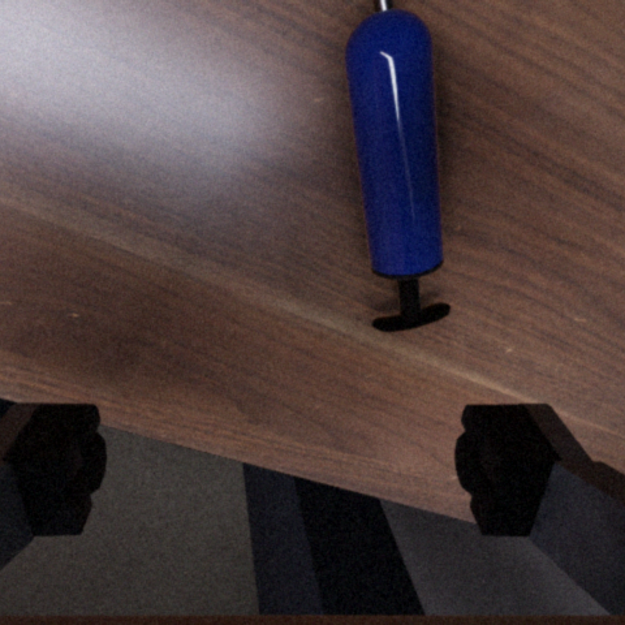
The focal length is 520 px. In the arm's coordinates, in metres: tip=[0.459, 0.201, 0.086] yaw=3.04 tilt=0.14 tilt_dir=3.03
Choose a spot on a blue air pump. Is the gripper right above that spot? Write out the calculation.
Blue air pump: pixel (396, 218)
Where the gripper would land: (229, 197)
Error right in the image ≈ 0.073 m
Error up in the image ≈ -0.002 m
Image right, in the arm's axes = (cos(yaw), sin(yaw)) = (cos(3.04), sin(3.04)) = (-0.995, 0.101)
Image up, in the arm's axes = (-sin(yaw), cos(yaw)) = (-0.101, -0.995)
Move = error right · image right + error up · image up = 0.073 · (-0.995, 0.101) + (-0.002) · (-0.101, -0.995) = (-0.072, 0.009) m
New position = tip + move = (0.459, 0.201) + (-0.072, 0.009) = (0.387, 0.210) m
Length of the move = √((-0.072)² + 0.009²) = 0.073 m
Lined up (within 0.02 m)? 0.073 ≥ 0.02, so no
